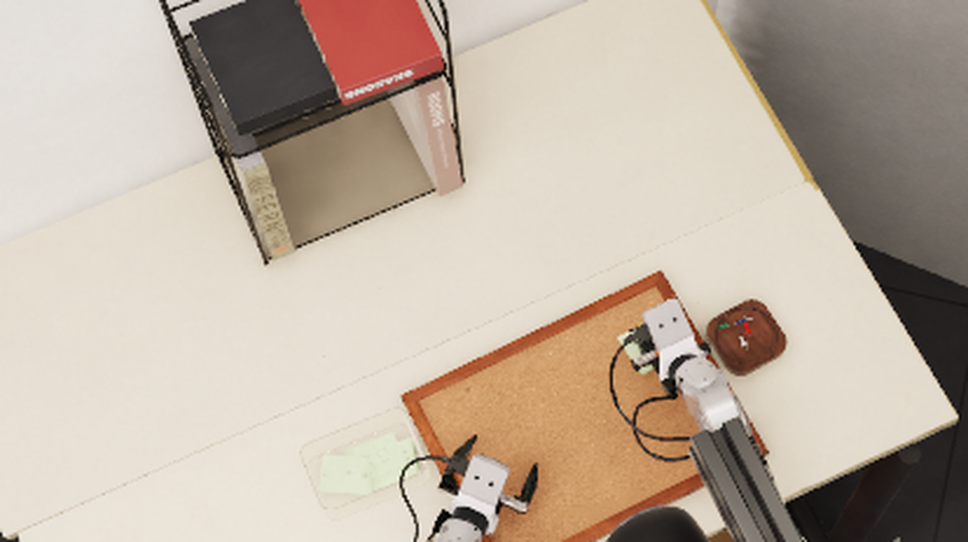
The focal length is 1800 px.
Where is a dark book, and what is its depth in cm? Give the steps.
Position in the image: (267, 85)
Endpoints: (213, 81), (313, 38)
Span in pixels = √((313 − 213)² + (81 − 38)²) = 109 px
Real span ≈ 13.5 cm
Depth = focal length × real span ÷ span in pixels = 1800 × 13.5 ÷ 109 = 222.9 cm
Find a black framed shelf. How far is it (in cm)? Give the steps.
Position in the image: (375, 167)
Endpoints: (203, 123), (448, 28)
Span in pixels = √((448 − 203)² + (123 − 28)²) = 263 px
Real span ≈ 34.5 cm
Depth = focal length × real span ÷ span in pixels = 1800 × 34.5 ÷ 263 = 236.1 cm
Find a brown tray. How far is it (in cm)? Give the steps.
Position in the image: (768, 344)
Endpoints: (717, 353), (776, 321)
Span in pixels = √((776 − 717)² + (353 − 321)²) = 67 px
Real span ≈ 9.3 cm
Depth = focal length × real span ÷ span in pixels = 1800 × 9.3 ÷ 67 = 249.9 cm
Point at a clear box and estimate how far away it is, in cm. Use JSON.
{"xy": [384, 419], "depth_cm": 239.0}
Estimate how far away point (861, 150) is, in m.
3.048
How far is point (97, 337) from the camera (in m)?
2.480
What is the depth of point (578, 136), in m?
2.561
